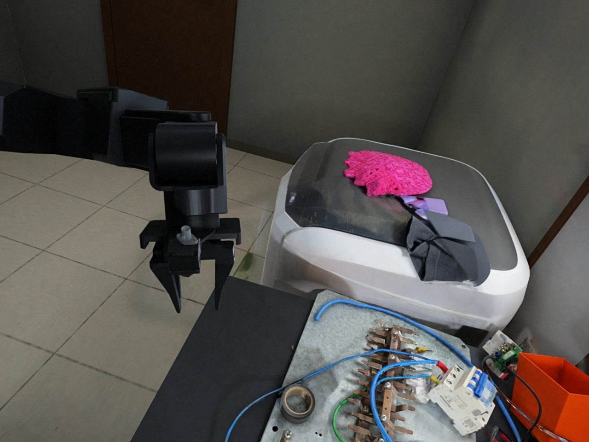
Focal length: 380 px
[request] What distance is the blue wire at 412,322 from the camera at?
[reply] ~74.6 centimeters
[request] What distance is the dark grey tape roll at 304,389 from the camera at?
[reply] ~57.6 centimeters
[request] What distance is the dark cloth at 434,243 from the camera at?
[reply] ~73.3 centimeters
[request] What distance is pixel 70,114 from the camera at?
[reply] ~55.9 centimeters
[request] What distance is the pink cloth at 389,169 from the camera at?
[reply] ~90.8 centimeters
[request] What distance is pixel 522,360 from the camera at?
[reply] ~63.5 centimeters
[request] what is distance of pixel 153,310 to the camera
[reply] ~165.8 centimeters
[request] In terms of distance to the camera, which is greater: pixel 47,384 or pixel 191,286?
[reply] pixel 191,286
